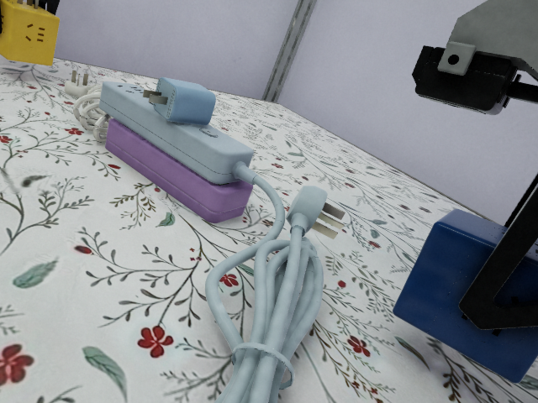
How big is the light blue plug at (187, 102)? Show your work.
True span ≈ 6.0 cm
Edge pixels: (143, 94), (214, 108)
Span in pixels = √((214 − 143)² + (108 − 94)²) = 72 px
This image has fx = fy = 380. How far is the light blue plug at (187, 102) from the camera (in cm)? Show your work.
Depth = focal length × true span / span in pixels = 380 × 6.0 / 72 = 31.7 cm
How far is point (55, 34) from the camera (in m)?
0.488
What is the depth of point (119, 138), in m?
0.361
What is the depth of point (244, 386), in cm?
15.0
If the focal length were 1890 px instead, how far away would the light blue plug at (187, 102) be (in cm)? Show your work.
Depth = focal length × true span / span in pixels = 1890 × 6.0 / 72 = 157.5 cm
